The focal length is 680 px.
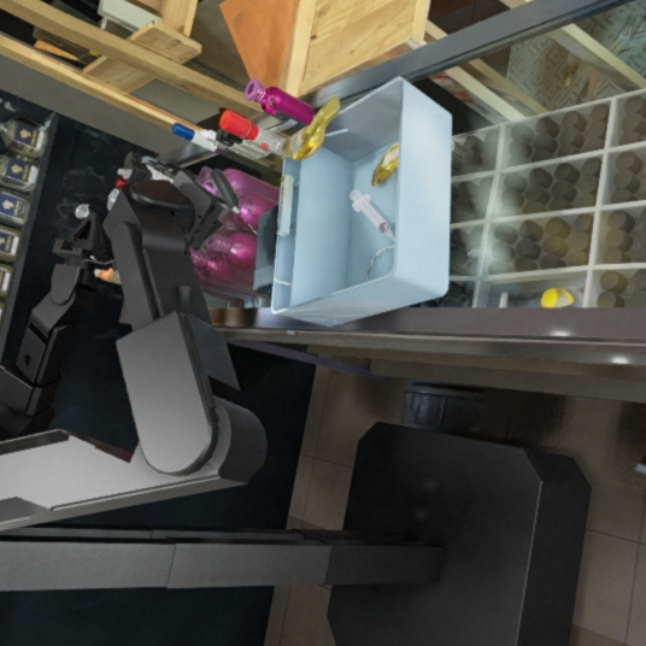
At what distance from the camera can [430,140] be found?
0.89m

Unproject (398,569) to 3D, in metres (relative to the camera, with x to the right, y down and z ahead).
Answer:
(0.167, 0.546, 1.489)

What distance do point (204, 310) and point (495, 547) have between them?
993mm

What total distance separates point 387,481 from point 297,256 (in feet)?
3.19

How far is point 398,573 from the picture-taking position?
1489 mm

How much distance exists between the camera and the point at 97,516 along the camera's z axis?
2042 millimetres

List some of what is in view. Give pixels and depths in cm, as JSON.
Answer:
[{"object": "purple bottle", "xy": [303, 115], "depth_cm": 119.8}]

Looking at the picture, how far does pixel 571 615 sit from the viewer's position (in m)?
1.51

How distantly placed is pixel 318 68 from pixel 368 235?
498 mm

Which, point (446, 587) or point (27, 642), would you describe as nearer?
point (446, 587)

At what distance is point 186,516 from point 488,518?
42.96 inches

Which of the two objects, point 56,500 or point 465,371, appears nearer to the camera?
point 56,500

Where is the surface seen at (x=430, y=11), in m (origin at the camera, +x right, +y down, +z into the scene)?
(0.380, -1.088, 2.421)

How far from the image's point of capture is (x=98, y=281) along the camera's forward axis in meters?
2.04

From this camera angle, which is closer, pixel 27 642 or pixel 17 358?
pixel 17 358

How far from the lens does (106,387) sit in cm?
205.9

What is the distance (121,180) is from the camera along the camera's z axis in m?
1.63

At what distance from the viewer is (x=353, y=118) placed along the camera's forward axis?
973mm
